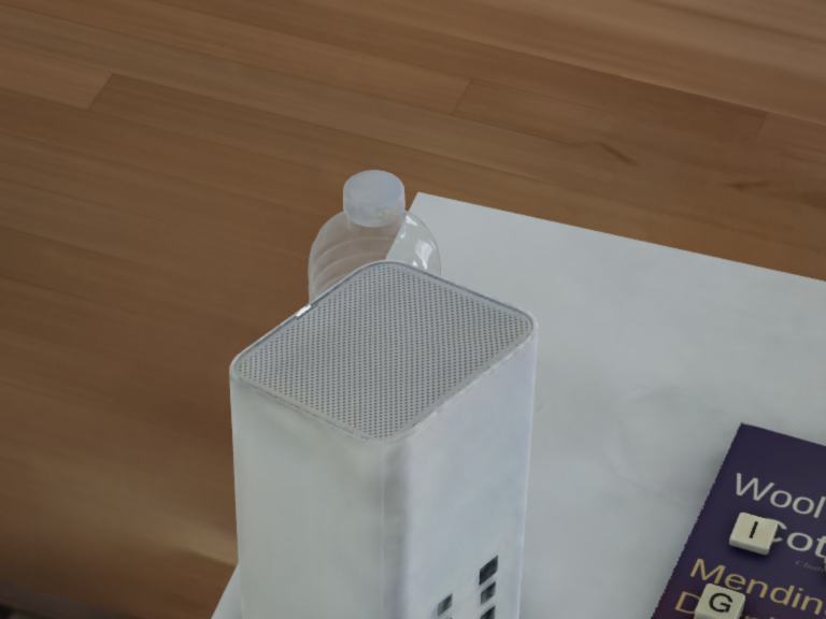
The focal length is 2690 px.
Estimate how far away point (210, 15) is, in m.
2.616
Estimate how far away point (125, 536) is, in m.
2.145
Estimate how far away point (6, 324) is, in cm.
231.5
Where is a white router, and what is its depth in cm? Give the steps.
Pixel: (357, 515)
Endpoints: (232, 439), (531, 439)
Span in the image = 531 - 232 = 299 px
True span: about 12.9 cm
Depth = focal length * true span / span in the image = 2690 * 12.9 / 299 = 116.1 cm
